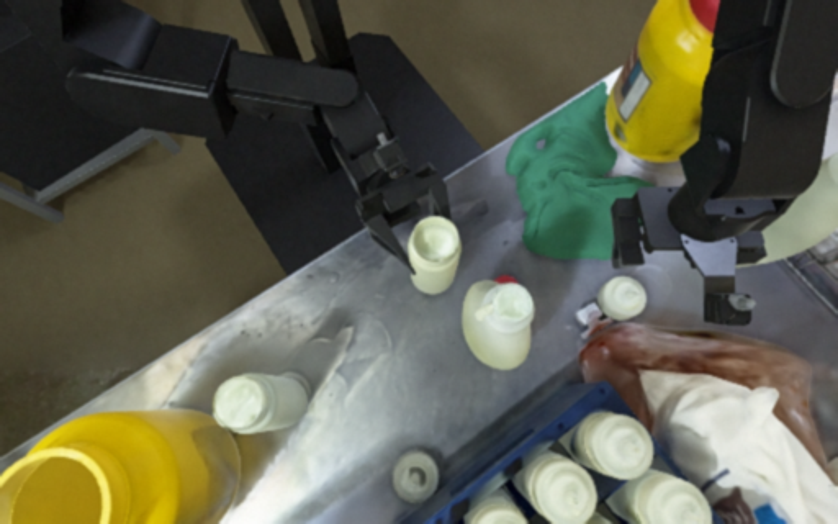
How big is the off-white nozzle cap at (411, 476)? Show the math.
Physical size ≈ 5.4 cm
Edge pixels: (392, 476), (438, 476)
Size in the image = 438 - 392 = 46 px
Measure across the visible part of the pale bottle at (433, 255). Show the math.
Physical size ≈ 5.5 cm
Edge pixels: (409, 255), (459, 255)
Size in the image = 459 - 409 = 50 px
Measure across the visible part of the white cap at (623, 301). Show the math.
Physical size ≈ 5.2 cm
Edge pixels: (612, 279), (631, 317)
Size in the image = sqrt((631 - 612)^2 + (317 - 279)^2) = 42 px
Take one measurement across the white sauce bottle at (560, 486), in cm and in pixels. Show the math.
Physical size ≈ 5.5 cm
Edge pixels: (537, 510), (581, 466)
Size in the image = sqrt((581 - 537)^2 + (510 - 466)^2) = 62 px
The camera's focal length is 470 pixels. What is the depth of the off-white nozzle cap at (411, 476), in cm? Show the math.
Depth = focal length * physical size / size in the image = 470 * 5.4 / 46 = 55.2 cm
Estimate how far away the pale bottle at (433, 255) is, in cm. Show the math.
Depth = focal length * physical size / size in the image = 470 * 5.5 / 50 = 51.7 cm
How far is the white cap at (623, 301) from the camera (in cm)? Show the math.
Depth = focal length * physical size / size in the image = 470 * 5.2 / 42 = 58.2 cm
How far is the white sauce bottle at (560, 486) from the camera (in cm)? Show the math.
Depth = focal length * physical size / size in the image = 470 * 5.5 / 62 = 41.7 cm
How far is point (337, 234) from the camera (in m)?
1.191
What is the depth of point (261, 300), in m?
0.637
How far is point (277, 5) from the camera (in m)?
0.740
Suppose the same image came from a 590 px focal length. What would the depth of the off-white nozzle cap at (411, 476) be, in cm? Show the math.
Depth = focal length * physical size / size in the image = 590 * 5.4 / 46 = 69.3 cm
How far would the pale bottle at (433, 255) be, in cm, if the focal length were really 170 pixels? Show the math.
Depth = focal length * physical size / size in the image = 170 * 5.5 / 50 = 18.7 cm
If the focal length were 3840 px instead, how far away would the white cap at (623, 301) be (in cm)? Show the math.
Depth = focal length * physical size / size in the image = 3840 * 5.2 / 42 = 475.4 cm
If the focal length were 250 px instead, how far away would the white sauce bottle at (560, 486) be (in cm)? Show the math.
Depth = focal length * physical size / size in the image = 250 * 5.5 / 62 = 22.2 cm
